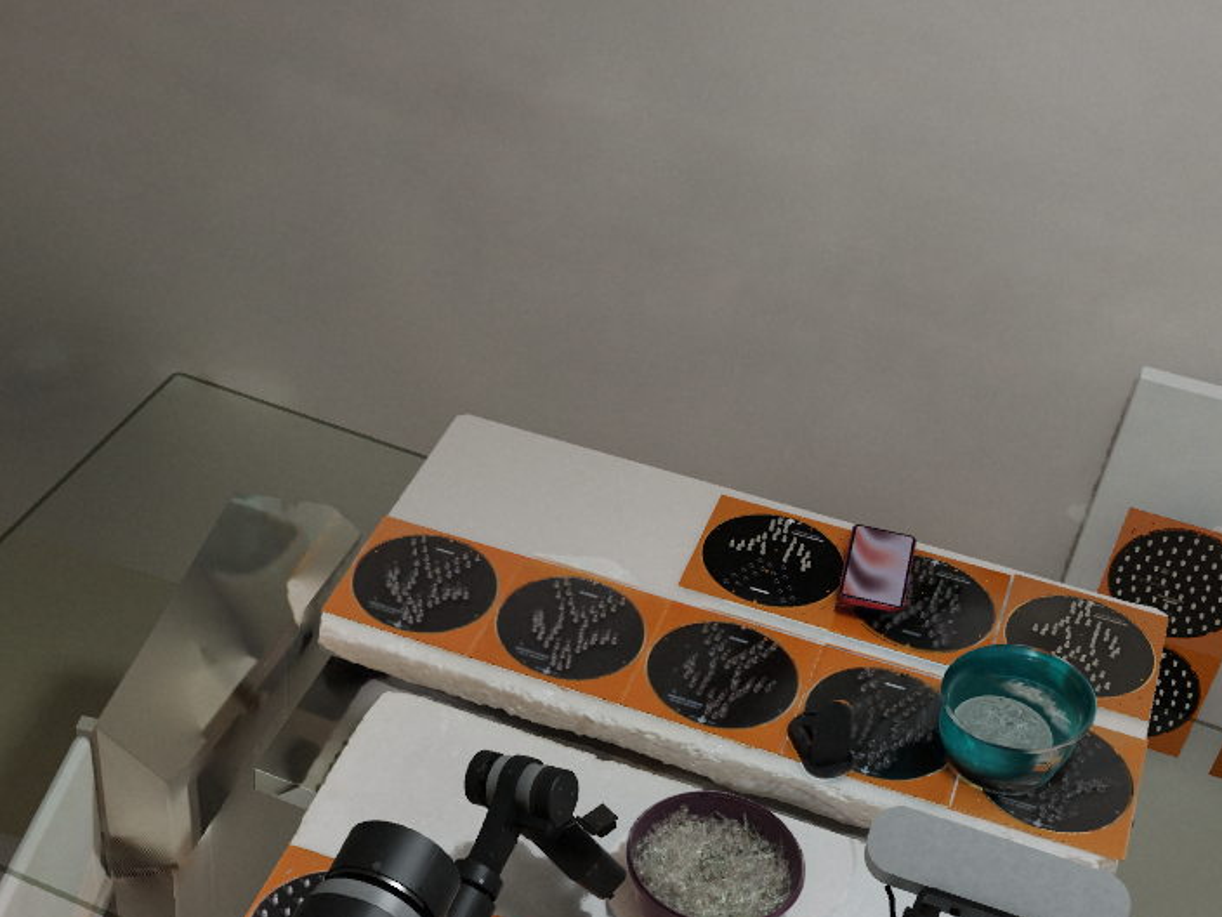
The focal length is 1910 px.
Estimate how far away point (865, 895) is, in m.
2.151
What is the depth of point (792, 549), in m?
2.535
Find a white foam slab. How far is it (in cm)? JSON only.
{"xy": [495, 476], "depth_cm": 261.9}
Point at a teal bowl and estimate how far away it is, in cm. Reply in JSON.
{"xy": [972, 674], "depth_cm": 229.8}
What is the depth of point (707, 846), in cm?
211.7
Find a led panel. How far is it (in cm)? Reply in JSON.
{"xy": [783, 573], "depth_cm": 250.0}
